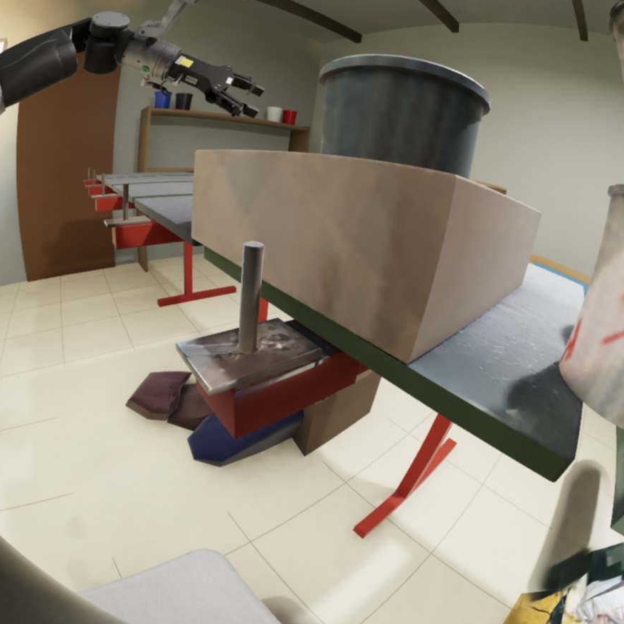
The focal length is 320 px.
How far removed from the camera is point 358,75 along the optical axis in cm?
23.4

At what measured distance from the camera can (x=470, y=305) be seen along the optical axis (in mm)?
230

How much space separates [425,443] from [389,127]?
0.848m

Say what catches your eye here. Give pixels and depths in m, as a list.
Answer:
- cardboard box [346, 261]: 0.202 m

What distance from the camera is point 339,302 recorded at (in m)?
0.214

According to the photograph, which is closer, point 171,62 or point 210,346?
point 210,346

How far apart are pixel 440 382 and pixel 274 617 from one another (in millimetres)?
619

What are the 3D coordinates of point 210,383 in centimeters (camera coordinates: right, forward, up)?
(-5.6, 16.9, -4.0)

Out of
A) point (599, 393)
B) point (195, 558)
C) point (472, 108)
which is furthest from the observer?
point (195, 558)

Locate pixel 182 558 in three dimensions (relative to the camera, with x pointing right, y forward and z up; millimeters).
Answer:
(-261, 492, -520)

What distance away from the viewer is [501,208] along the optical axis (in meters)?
0.203

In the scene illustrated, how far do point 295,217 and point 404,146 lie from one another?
0.121 metres

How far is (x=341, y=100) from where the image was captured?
259mm

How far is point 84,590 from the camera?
1.140 ft

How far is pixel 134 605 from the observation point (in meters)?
0.361

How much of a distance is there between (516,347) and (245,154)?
282 millimetres

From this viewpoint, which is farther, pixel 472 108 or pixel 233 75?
pixel 233 75

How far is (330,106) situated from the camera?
276 millimetres
